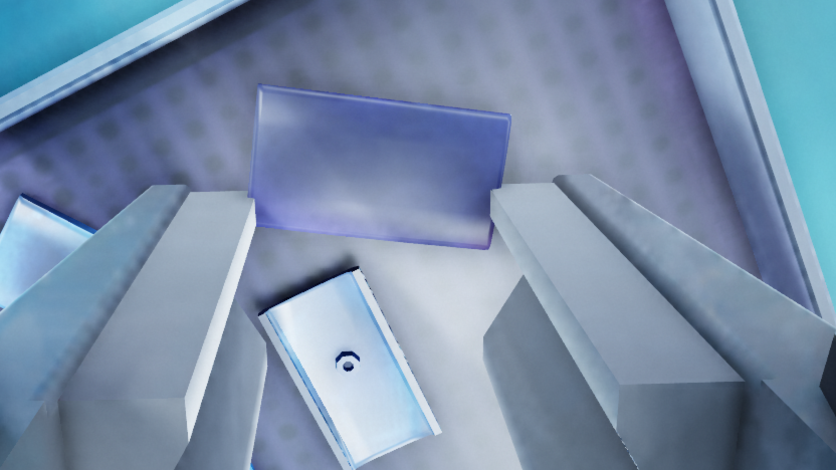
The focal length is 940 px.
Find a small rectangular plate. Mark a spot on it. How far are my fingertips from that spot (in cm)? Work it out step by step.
Where the fingertips would meet: pixel (374, 281), depth ≈ 10.9 cm
Small rectangular plate: pixel (405, 164), depth ≈ 10.2 cm
Ahead = object depth − fingertip depth = 10.2 − 10.9 = -0.7 cm
Right of the fingertips ≈ 0.3 cm
Down from the fingertips ≈ -1.2 cm
Total distance = √(ahead² + right² + down²) = √((-0.7)² + 0.3² + (-1.2)²) = 1.4 cm
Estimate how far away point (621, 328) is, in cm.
6.5
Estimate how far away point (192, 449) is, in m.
0.077
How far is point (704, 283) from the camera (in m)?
0.070
